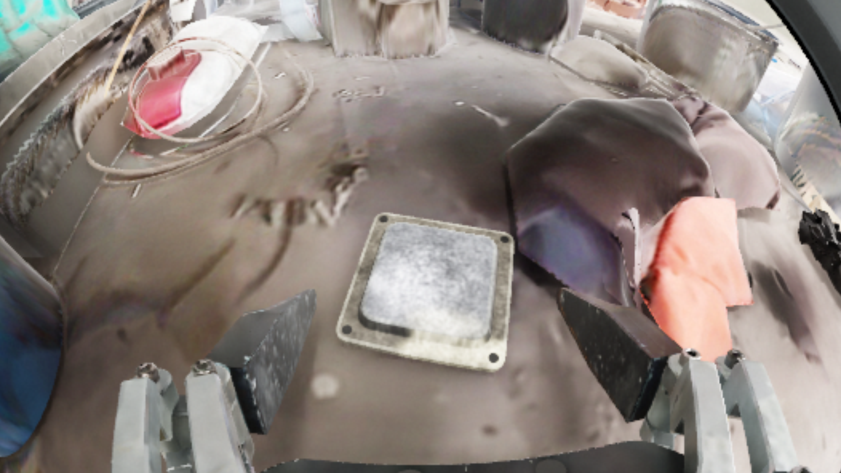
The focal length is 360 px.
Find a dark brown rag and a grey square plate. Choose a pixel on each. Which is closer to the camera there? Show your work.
Dark brown rag: pixel (629, 157), depth ≈ 15.9 cm
Grey square plate: pixel (440, 299), depth ≈ 13.4 cm
Depths: 13.4 < 15.9
Closer: grey square plate
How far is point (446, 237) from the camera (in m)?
0.152
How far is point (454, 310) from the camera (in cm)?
13.1
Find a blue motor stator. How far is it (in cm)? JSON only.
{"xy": [16, 309], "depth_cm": 9.1}
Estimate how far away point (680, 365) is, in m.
0.060
